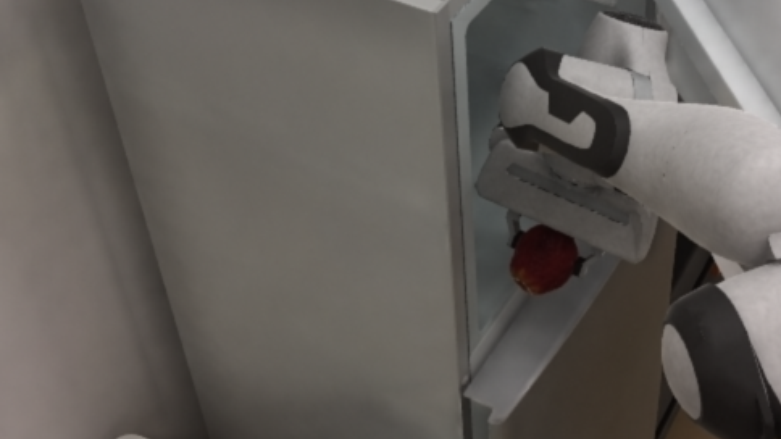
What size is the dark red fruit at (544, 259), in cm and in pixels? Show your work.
Real span ~ 7.5 cm
Opposite edges: (529, 293), (557, 230)
Span in pixels = sqrt((557 - 529)**2 + (293 - 230)**2) = 69 px
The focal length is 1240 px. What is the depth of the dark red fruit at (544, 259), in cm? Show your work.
Depth = focal length * real span / span in pixels = 1240 * 7.5 / 69 = 134.8 cm
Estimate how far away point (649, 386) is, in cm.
194.3
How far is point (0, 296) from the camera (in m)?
1.426
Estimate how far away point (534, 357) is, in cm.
141.2
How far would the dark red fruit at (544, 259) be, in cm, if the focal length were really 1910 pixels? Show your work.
Depth = focal length * real span / span in pixels = 1910 * 7.5 / 69 = 207.6 cm
